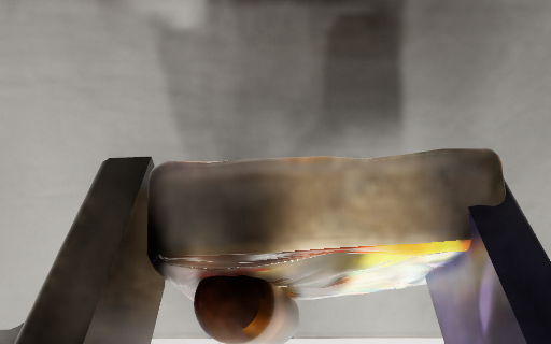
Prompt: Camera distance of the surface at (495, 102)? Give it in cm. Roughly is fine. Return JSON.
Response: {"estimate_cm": 12}

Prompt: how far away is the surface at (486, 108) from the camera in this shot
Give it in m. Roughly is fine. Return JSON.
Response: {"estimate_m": 0.12}

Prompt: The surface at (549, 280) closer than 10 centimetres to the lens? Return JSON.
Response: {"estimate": true}

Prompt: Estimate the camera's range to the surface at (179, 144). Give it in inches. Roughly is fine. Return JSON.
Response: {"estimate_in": 5}

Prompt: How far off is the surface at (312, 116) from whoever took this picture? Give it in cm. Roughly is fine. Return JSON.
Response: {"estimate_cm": 12}

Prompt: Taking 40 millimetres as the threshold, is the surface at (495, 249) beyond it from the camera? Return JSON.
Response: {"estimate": true}

